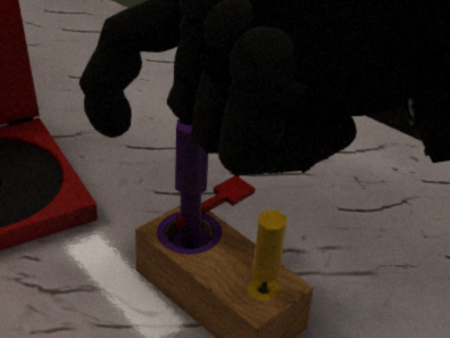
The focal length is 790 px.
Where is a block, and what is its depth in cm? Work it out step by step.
Pixel: (226, 273)
Edges: (154, 219), (294, 337)
Size in the image = sqrt((294 - 154)^2 + (337 - 219)^2) = 183 px
True size: about 13.7 cm
Depth = focal length * true size / size in the image = 790 * 13.7 / 183 = 59.1 cm
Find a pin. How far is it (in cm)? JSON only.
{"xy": [274, 241], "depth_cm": 51.1}
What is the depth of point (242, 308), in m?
0.535
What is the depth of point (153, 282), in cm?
59.6
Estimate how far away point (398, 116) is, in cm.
101.6
